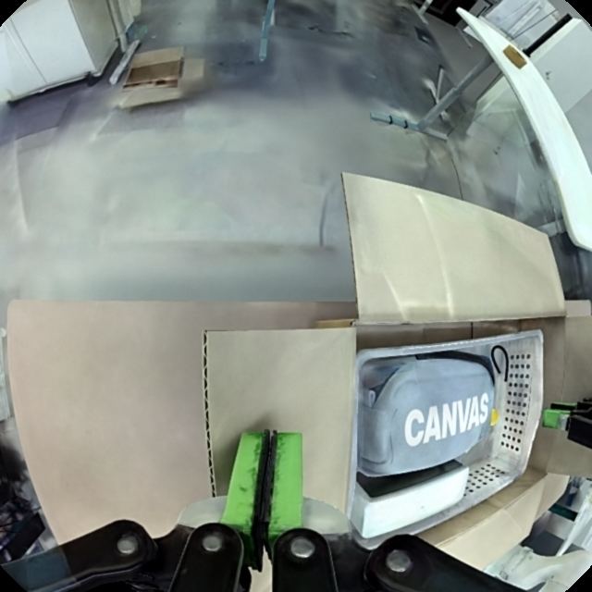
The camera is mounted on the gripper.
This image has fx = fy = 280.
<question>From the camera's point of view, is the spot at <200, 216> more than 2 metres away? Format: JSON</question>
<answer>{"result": false}</answer>
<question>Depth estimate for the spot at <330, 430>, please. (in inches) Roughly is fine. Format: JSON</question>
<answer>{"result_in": 6}</answer>
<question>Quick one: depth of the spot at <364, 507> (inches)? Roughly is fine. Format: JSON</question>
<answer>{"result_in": 8}</answer>
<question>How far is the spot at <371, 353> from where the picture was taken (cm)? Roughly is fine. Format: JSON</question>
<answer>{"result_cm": 20}</answer>
